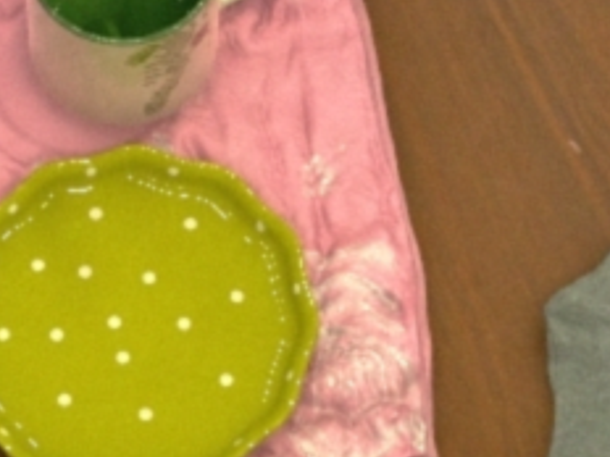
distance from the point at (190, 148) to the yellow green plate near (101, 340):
0.4 ft
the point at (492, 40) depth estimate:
7.4 ft
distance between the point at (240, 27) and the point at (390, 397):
0.8 ft
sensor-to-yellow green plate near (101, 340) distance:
7.1 ft
